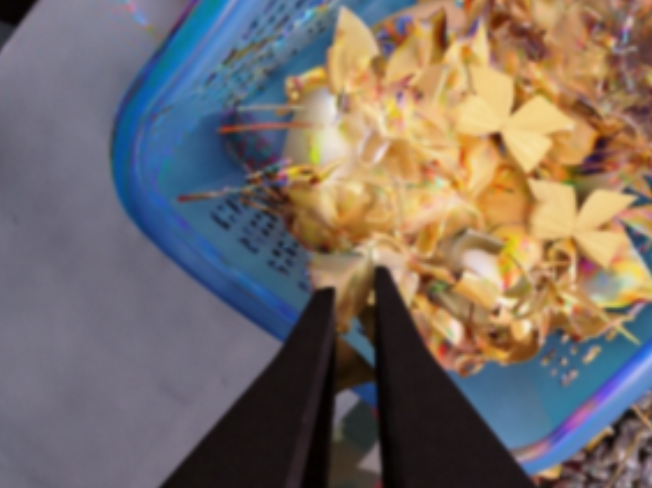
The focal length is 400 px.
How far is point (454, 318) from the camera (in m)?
0.156
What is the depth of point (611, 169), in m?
0.170
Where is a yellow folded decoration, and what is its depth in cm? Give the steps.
Pixel: (350, 61)
Edge pixels: (352, 13), (352, 91)
Size in pixels = 91 - 13 = 78 px
Physical size ≈ 2.7 cm
Depth = focal length × physical size / size in pixels = 400 × 2.7 / 78 = 13.8 cm
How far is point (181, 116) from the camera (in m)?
0.152
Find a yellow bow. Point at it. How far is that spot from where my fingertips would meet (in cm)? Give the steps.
Where the fingertips would meet: pixel (356, 287), depth ≈ 10.6 cm
Yellow bow: pixel (525, 126), depth ≈ 15.0 cm
Forward = object depth - fingertip depth = 15.0 - 10.6 = 4.4 cm
Right of the fingertips ≈ 6.2 cm
Down from the fingertips ≈ -5.1 cm
Distance = √(forward² + right² + down²) = √(4.4² + 6.2² + (-5.1)²) = 9.2 cm
